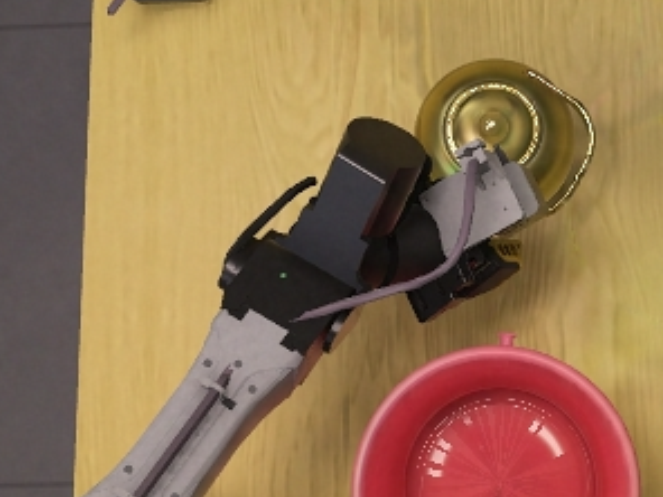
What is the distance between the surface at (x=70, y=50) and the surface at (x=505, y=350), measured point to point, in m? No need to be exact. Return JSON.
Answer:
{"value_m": 1.2}
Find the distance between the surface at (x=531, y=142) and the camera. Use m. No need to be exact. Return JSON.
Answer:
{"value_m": 1.3}
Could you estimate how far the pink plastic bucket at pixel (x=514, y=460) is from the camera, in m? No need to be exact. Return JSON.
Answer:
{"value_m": 1.4}
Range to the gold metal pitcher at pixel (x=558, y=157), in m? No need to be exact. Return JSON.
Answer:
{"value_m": 1.3}
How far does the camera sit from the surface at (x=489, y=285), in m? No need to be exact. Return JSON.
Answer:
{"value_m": 1.2}
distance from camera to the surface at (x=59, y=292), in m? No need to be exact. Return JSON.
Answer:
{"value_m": 2.2}
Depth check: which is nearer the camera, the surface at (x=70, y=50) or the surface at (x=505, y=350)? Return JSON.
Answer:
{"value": "surface at (x=505, y=350)"}
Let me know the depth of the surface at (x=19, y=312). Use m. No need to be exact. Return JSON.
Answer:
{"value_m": 2.2}
